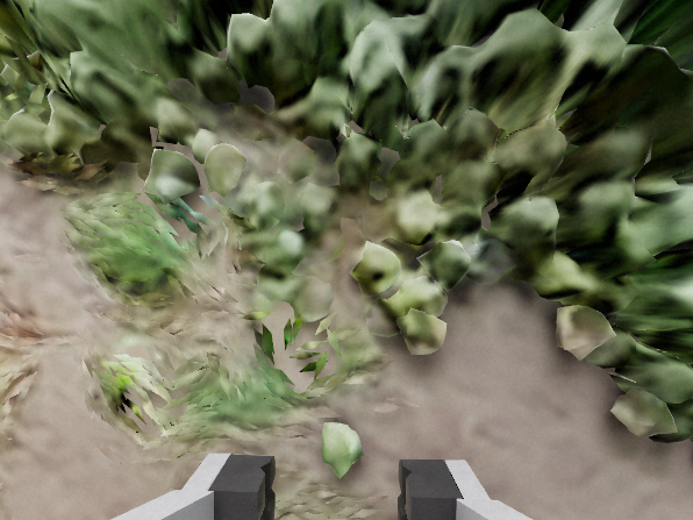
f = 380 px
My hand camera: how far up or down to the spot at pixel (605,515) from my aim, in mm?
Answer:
Down by 21 mm.
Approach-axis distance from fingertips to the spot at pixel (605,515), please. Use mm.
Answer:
21 mm.
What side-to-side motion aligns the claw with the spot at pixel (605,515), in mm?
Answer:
Right by 77 mm.
